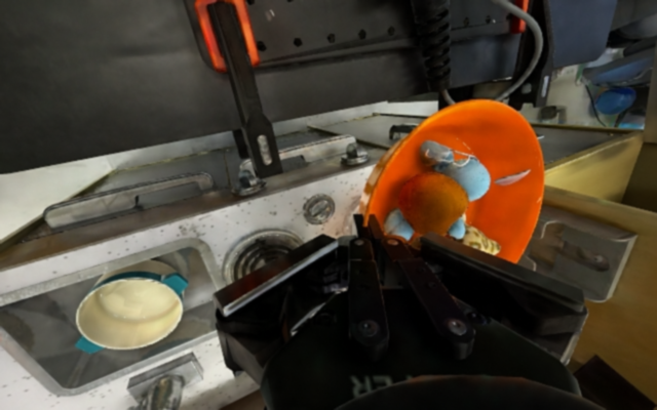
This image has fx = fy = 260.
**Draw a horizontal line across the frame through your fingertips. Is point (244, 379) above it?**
No.

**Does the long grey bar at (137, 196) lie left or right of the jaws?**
Left.

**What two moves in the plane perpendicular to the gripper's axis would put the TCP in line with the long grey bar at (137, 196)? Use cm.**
Left 34.7 centimetres, down 6.7 centimetres.

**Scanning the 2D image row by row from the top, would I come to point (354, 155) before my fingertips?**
Yes.

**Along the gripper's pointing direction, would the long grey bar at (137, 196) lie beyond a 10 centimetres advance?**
Yes.

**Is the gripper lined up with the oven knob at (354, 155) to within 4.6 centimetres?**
Yes.

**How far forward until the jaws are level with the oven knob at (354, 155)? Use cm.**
29.7 centimetres.

